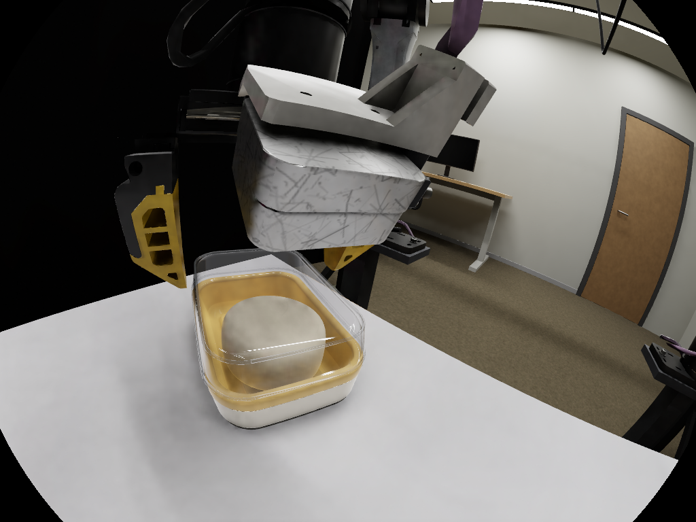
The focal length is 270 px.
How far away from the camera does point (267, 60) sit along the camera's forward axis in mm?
87

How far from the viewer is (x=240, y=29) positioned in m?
0.086

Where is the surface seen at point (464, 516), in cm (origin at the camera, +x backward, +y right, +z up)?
(-8.1, 5.9, -13.0)

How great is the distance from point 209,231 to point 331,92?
1132 mm

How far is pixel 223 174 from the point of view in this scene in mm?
951

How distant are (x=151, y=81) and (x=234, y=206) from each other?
0.633 meters

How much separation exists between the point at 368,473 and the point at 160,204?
0.524 ft

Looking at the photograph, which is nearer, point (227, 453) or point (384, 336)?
point (227, 453)

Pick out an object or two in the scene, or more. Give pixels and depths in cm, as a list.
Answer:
- clear plastic container (249, 336): 11.4 cm

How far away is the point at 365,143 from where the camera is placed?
0.208 feet

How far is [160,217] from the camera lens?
0.342 feet

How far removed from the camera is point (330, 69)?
4.06 inches

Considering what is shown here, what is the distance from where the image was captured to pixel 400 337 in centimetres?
22.5

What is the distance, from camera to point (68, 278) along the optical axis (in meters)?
0.615

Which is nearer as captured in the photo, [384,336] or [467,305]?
[384,336]

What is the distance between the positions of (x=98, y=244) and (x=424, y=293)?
1.759 metres

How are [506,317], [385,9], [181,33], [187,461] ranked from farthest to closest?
[506,317] > [385,9] > [187,461] > [181,33]

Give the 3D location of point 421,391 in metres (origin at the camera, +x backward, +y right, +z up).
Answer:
(-0.168, 0.052, -0.092)
